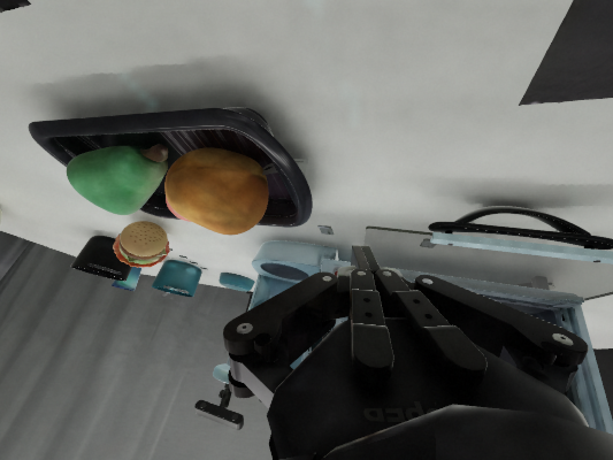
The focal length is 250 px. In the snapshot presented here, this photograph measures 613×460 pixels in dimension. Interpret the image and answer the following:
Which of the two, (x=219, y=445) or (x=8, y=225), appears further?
(x=219, y=445)

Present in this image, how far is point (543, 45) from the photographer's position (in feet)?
0.366

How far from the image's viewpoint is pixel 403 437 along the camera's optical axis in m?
0.036

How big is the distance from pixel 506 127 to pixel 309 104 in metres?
0.127

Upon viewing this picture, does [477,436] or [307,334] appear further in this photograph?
[307,334]

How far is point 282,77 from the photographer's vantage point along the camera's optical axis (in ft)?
0.508

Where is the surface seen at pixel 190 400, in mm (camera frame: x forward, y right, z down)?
(1121, -516, 765)

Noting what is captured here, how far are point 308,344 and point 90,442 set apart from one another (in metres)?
1.676

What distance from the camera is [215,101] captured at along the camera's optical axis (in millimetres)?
183

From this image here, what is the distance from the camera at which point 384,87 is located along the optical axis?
0.480ft

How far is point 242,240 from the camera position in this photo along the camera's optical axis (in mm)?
450

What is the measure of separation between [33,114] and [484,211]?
422 mm

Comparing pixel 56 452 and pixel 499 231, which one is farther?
pixel 56 452

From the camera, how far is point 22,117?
0.253 m

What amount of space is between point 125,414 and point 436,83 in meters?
1.643

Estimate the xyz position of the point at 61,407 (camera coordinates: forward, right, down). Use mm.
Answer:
(1252, -1195, 871)

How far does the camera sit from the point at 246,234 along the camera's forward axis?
1.359 ft

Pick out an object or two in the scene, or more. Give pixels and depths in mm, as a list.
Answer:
- green pear [99,176]: 227 mm
- toy hamburger [133,251]: 412 mm
- teal pot [190,276]: 701 mm
- orange rounded toy [236,200]: 198 mm
